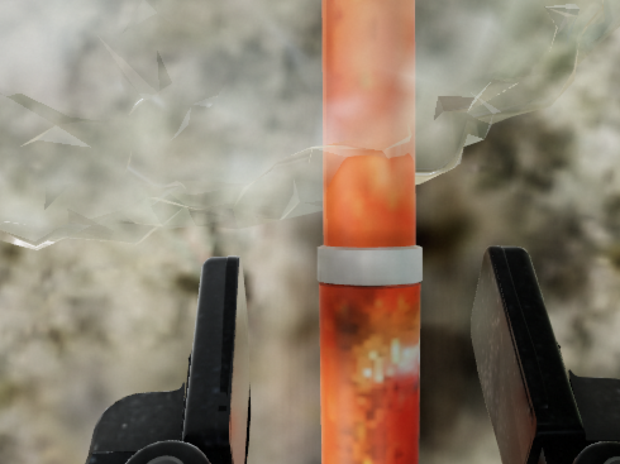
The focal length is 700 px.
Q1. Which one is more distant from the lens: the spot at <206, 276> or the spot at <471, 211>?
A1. the spot at <471, 211>

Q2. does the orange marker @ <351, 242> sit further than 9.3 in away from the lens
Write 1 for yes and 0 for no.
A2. 0

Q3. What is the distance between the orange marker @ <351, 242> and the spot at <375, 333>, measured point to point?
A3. around 0.6 in

